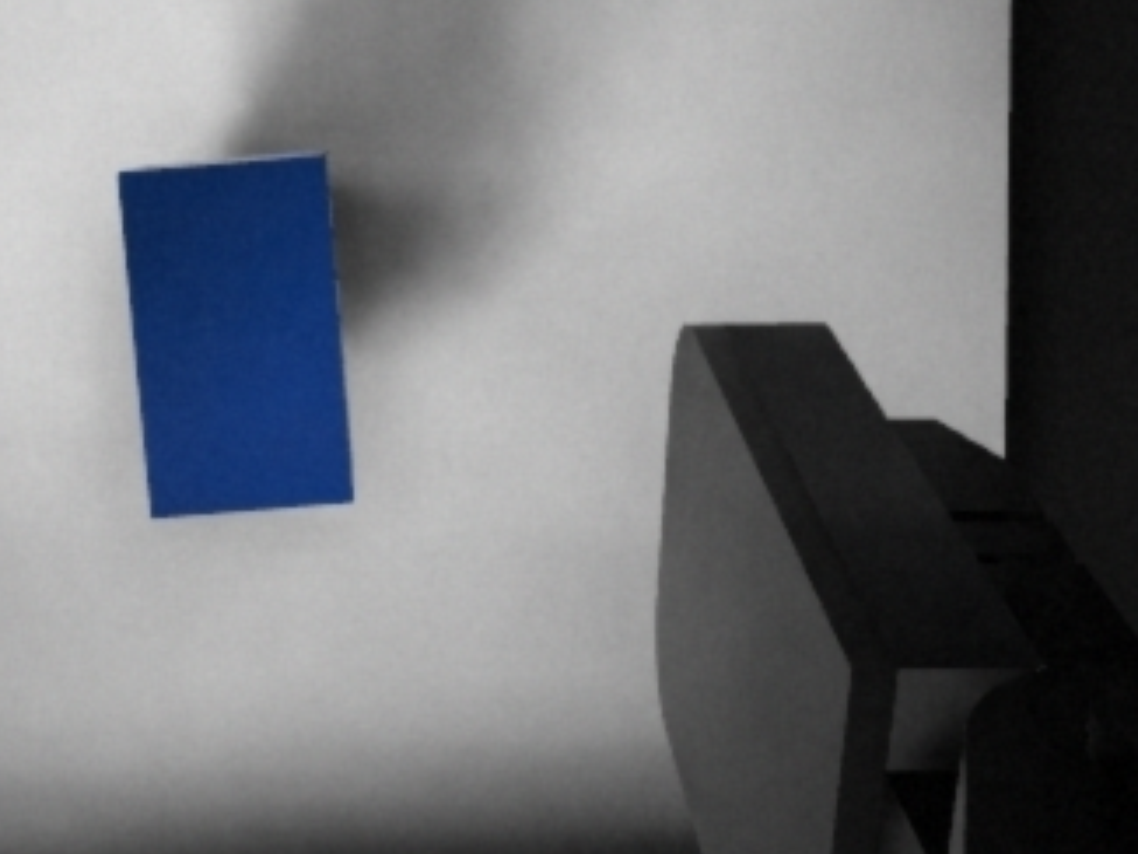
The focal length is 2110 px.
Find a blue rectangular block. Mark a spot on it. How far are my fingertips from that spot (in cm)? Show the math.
Where the fingertips would meet: pixel (281, 544), depth ≈ 10.4 cm
Blue rectangular block: pixel (274, 288), depth ≈ 12.5 cm
Forward = object depth - fingertip depth = 12.5 - 10.4 = 2.1 cm
Right of the fingertips ≈ -0.1 cm
Down from the fingertips ≈ -1.4 cm
Total distance = √(forward² + right² + down²) = √(2.1² + (-0.1)² + (-1.4)²) = 2.5 cm
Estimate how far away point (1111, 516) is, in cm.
16.1
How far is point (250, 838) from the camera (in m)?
0.158
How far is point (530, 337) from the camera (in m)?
0.152
